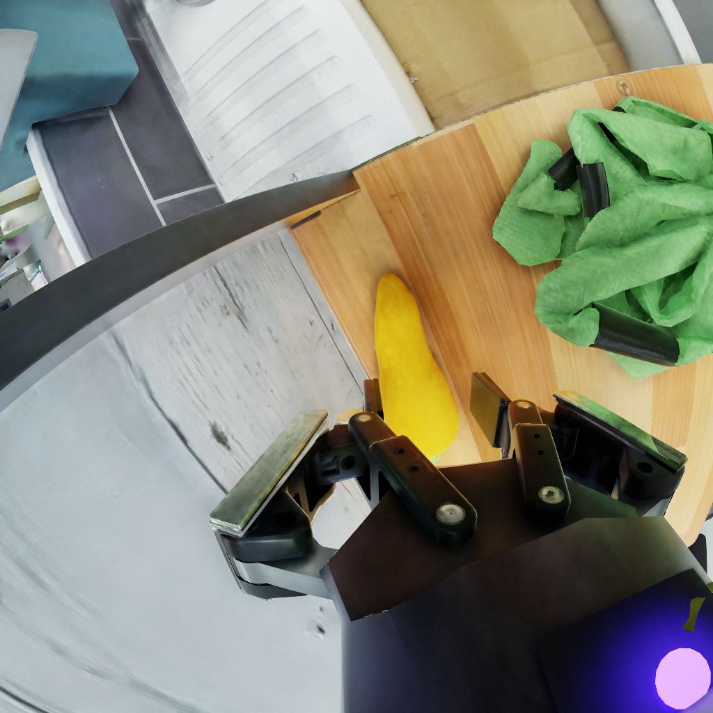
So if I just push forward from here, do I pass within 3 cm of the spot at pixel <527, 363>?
No.
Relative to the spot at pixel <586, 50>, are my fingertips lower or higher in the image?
Lower.
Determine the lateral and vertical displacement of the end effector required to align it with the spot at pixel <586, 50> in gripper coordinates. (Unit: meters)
right 0.110 and up 0.213
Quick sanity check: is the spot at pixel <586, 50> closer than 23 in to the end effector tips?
Yes.
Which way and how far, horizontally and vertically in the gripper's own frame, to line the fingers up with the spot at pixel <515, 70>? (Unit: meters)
right 0.069 and up 0.195
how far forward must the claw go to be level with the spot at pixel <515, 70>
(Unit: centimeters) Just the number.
4.9
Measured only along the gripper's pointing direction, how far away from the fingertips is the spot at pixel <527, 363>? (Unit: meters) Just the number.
0.007
